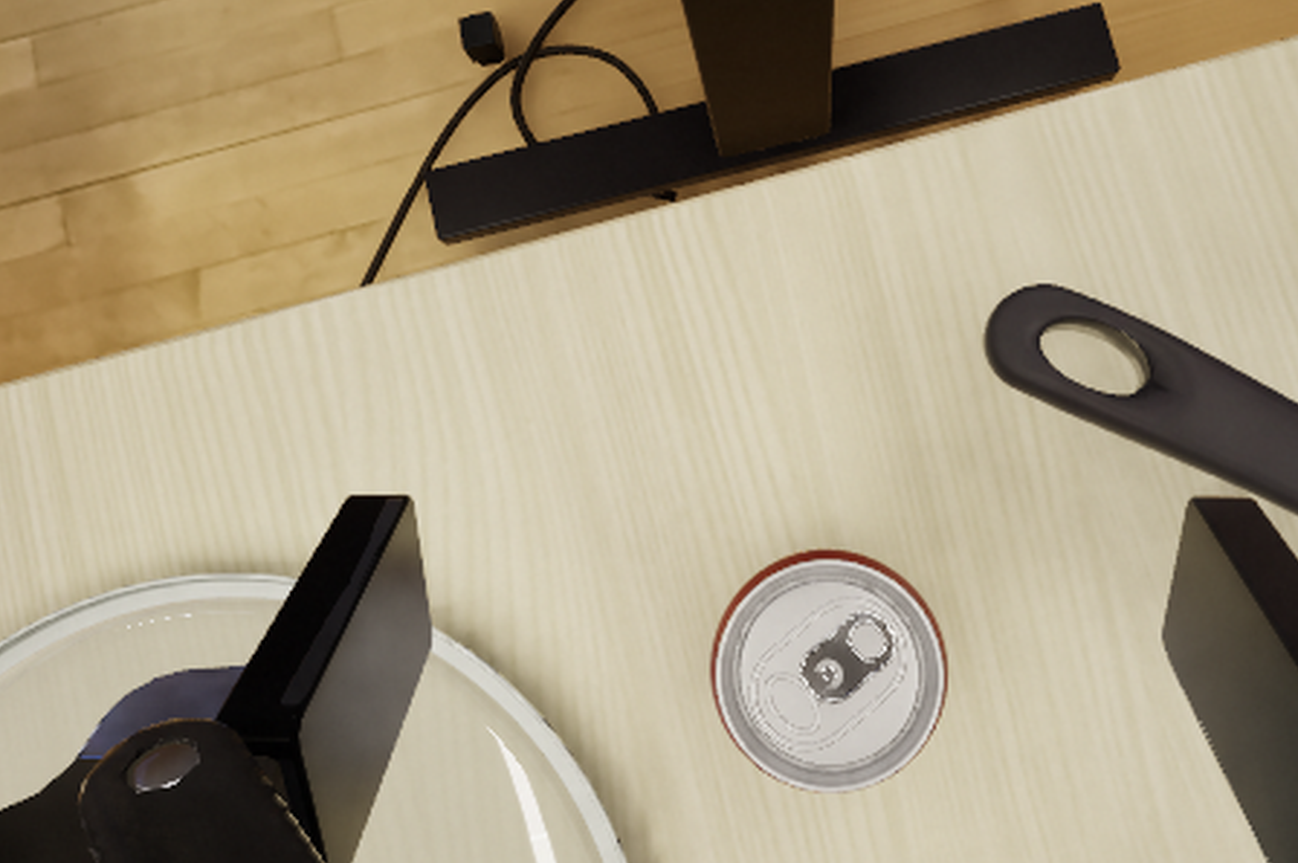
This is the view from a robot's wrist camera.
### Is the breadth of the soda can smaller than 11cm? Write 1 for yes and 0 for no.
1

